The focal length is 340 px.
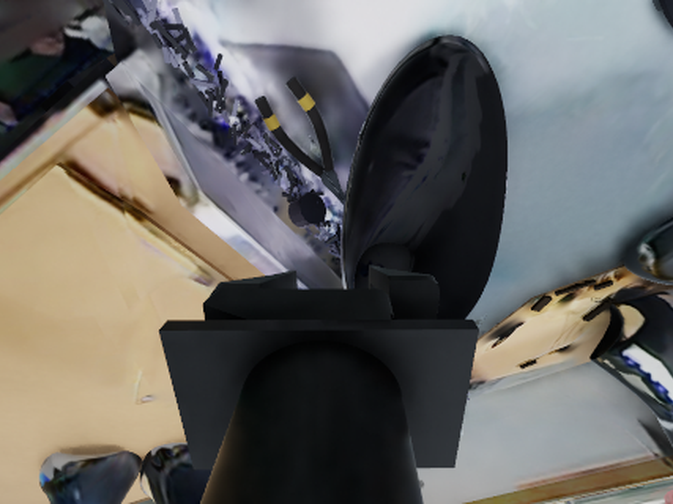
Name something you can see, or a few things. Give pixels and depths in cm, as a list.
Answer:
- dark pliers (325, 172): 28.9 cm

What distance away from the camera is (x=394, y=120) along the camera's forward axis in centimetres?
26.0

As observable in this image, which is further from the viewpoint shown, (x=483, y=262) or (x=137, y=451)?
(x=137, y=451)

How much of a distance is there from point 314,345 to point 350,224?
0.601 ft

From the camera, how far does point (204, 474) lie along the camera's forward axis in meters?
0.597

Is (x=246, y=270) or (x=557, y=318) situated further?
(x=557, y=318)

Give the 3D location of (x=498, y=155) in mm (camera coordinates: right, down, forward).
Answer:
(122, -73, 253)

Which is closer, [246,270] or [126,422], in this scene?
[246,270]

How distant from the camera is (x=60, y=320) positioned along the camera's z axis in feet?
1.258

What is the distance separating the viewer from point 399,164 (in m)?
0.282

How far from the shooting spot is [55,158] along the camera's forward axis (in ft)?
0.880

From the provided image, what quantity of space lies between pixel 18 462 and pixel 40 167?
658 millimetres

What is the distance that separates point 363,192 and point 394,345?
189mm

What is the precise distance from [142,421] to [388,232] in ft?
1.675

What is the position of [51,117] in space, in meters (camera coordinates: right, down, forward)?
(-0.203, -0.097, 0.253)

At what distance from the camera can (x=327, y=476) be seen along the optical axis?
0.231ft

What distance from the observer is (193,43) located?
221 millimetres

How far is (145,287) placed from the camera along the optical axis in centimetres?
35.8
